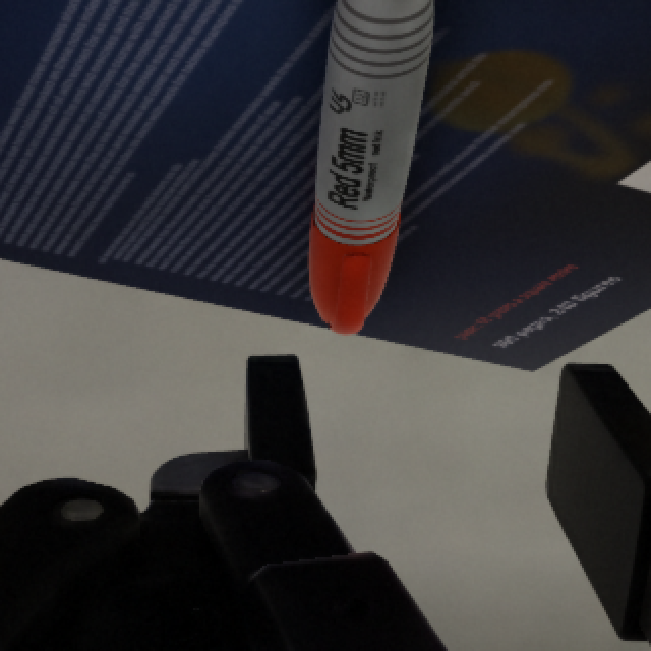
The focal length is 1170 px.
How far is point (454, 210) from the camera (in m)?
0.307
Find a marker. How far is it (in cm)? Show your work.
Position in the image: (371, 135)
Edges: (321, 114), (416, 125)
Span in the image = √((416 - 321)² + (125 - 114)²) = 96 px
Actual span ≈ 2.0 cm
Distance = focal length · actual span / span in the image = 1170 · 2.0 / 96 = 24.4 cm
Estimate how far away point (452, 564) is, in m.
0.484
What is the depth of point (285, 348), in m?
0.547
